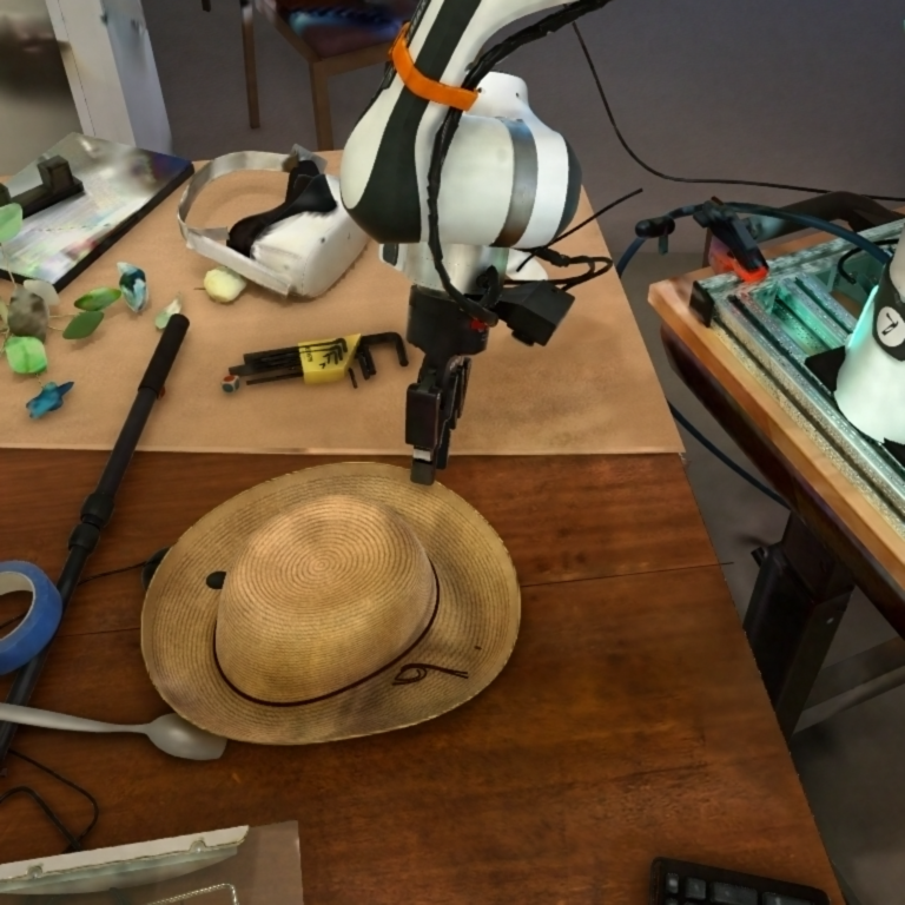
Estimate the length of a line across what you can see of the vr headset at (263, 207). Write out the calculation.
Real size ≈ 22.7 cm
Edges: (196, 172), (356, 256)
Size in the image = √((356 - 196)² + (256 - 172)²) = 181 px
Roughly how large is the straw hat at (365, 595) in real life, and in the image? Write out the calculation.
Real size ≈ 33.7 cm
Edges: (140, 641), (513, 566)
Size in the image = √((513 - 140)² + (641 - 566)²) = 380 px
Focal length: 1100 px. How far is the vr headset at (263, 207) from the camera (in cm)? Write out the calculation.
Depth = focal length · real size / size in the image = 1100 · 22.7 / 181 = 138.0 cm
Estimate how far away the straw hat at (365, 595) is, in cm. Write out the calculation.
Depth = focal length · real size / size in the image = 1100 · 33.7 / 380 = 97.6 cm
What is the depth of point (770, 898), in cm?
81.3
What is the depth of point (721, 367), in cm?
114.4
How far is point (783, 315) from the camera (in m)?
1.18
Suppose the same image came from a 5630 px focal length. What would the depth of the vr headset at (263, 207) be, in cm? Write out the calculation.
Depth = focal length · real size / size in the image = 5630 · 22.7 / 181 = 706.1 cm
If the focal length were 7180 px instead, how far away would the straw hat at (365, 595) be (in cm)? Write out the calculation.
Depth = focal length · real size / size in the image = 7180 · 33.7 / 380 = 636.8 cm
